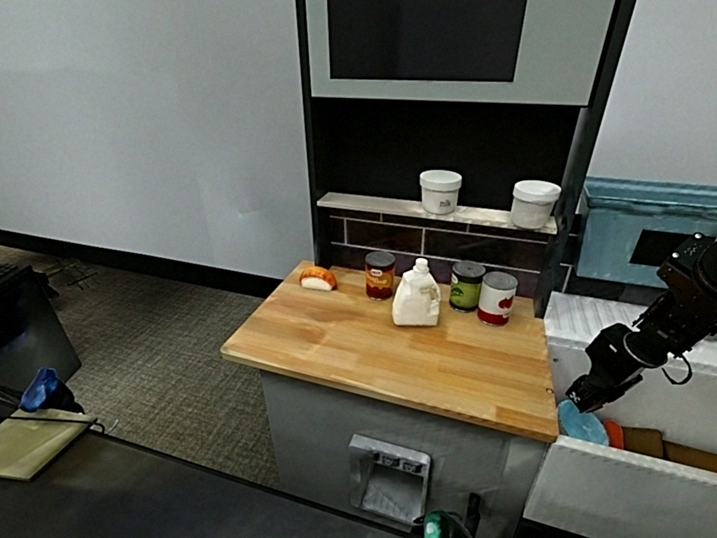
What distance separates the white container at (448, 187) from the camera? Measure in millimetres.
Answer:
around 501 millimetres
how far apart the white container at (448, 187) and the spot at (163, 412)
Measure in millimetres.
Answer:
around 1027 millimetres
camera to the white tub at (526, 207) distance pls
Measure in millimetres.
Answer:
around 470 millimetres
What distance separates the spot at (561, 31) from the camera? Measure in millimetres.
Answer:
around 387 millimetres
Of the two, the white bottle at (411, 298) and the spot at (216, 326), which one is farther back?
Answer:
the spot at (216, 326)
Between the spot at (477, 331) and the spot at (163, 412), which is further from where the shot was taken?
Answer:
the spot at (163, 412)
